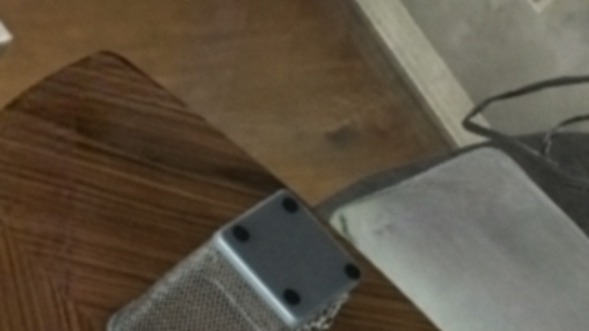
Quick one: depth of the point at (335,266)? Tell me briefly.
79 cm or so.
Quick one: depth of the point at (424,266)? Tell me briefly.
134 cm or so.
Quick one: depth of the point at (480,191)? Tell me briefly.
148 cm or so.
